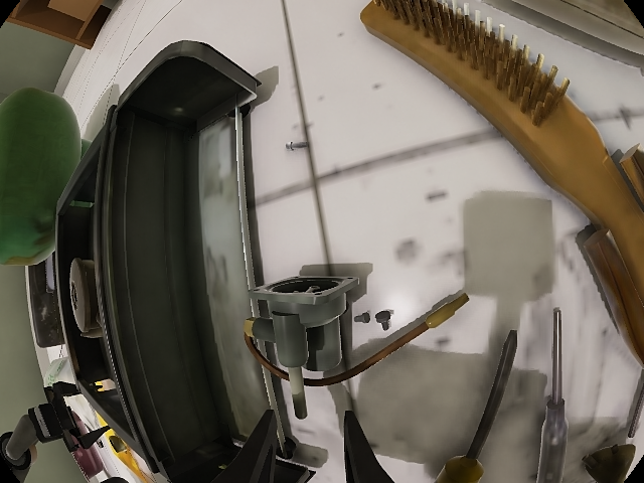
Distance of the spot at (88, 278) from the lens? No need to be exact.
About 17 cm

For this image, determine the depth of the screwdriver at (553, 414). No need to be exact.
About 7 cm

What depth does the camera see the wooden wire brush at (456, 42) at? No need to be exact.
About 10 cm

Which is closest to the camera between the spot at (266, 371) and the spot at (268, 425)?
The spot at (268, 425)

